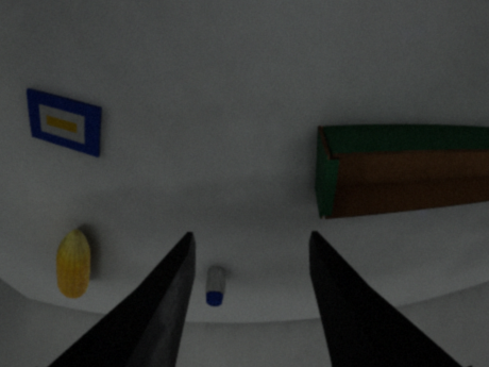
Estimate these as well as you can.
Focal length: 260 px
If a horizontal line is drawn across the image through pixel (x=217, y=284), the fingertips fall above it.
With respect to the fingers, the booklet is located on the left.
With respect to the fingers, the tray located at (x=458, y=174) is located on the right.
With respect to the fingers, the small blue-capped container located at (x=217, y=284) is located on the left.
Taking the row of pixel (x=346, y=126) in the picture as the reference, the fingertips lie below it.
